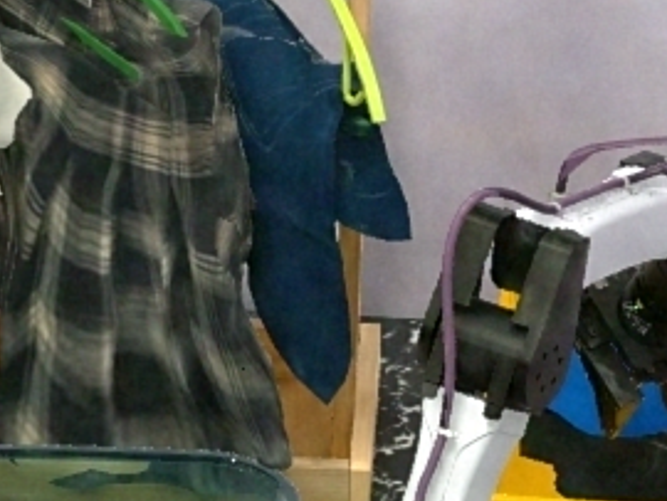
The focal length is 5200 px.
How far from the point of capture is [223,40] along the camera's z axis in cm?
394.2

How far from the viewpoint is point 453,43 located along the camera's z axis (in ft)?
14.082

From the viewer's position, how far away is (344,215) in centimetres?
391.8

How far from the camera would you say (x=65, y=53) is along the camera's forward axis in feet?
13.131

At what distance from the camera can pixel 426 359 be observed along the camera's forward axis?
3.643 meters

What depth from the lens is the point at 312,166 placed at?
389.5cm

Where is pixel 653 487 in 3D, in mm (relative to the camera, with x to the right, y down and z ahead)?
(254, 188, 4122)

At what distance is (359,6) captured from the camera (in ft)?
13.049

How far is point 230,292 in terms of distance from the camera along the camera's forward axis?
393.9 centimetres

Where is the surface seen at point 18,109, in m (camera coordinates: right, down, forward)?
(-0.241, -0.108, 3.986)

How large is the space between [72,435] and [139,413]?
0.196 ft

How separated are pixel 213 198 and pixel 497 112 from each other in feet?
1.541

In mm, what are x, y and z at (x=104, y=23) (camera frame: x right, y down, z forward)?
(-175, -175, 3996)

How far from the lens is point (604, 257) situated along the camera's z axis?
12.114ft
